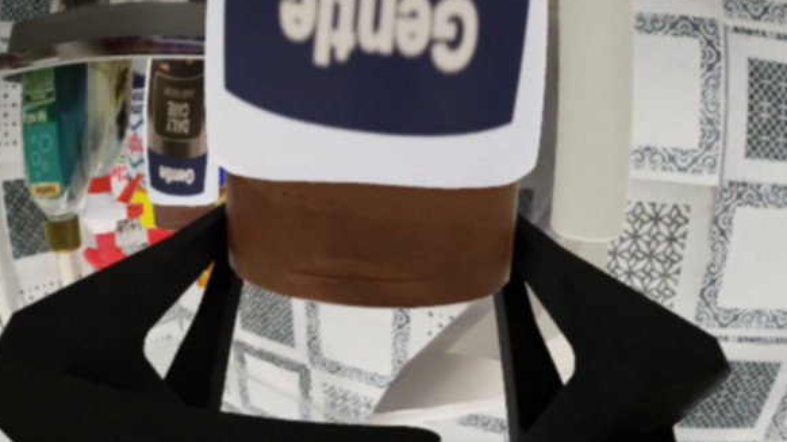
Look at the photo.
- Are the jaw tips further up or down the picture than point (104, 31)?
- down
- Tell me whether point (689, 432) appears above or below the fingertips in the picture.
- below
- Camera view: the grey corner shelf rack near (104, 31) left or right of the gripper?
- left
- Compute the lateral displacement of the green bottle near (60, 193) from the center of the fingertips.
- left 31.4 centimeters
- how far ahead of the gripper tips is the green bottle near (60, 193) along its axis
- approximately 16.0 centimeters
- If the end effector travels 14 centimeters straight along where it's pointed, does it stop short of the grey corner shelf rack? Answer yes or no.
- yes
